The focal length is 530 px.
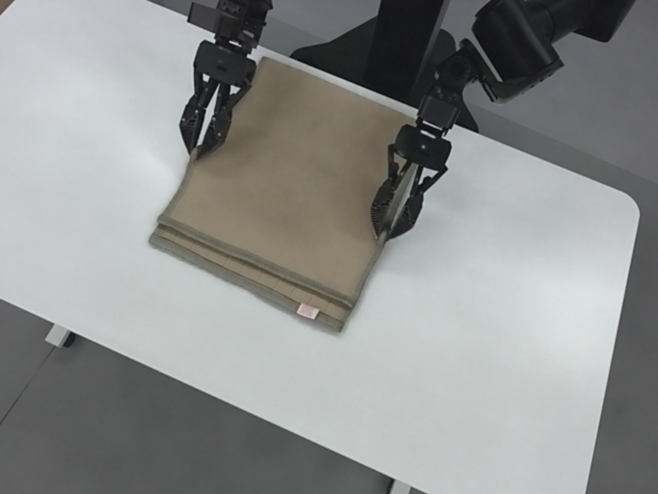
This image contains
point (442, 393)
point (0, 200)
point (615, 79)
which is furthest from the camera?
point (615, 79)

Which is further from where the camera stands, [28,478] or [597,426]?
[28,478]

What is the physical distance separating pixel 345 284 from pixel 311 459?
0.847 meters

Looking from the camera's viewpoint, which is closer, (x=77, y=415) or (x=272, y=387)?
(x=272, y=387)

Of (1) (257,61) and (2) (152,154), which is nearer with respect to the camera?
(2) (152,154)

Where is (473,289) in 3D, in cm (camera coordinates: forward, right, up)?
(84.9, 23.0, -6.7)

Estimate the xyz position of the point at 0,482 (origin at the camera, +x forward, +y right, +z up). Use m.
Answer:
(1.379, -0.849, -0.607)

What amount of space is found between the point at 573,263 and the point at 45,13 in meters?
1.035

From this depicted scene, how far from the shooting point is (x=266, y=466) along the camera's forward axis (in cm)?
145.5

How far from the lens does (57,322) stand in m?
0.768

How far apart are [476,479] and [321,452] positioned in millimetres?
815

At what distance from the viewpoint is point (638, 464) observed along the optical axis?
1.553 m

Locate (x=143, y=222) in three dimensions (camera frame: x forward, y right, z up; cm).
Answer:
(84.0, -29.2, 3.9)

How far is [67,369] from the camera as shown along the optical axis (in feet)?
4.918

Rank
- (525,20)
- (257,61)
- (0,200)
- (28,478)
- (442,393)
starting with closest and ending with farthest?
(525,20) < (442,393) < (0,200) < (257,61) < (28,478)

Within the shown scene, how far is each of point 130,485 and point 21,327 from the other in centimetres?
54.8

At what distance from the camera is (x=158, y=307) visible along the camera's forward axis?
790mm

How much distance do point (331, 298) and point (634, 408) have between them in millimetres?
1286

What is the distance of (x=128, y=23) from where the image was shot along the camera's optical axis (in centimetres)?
99.0

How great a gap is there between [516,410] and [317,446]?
2.726ft

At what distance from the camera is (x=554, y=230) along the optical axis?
905mm

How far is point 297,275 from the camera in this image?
0.817 meters

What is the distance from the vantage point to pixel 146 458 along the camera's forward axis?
1.433 metres
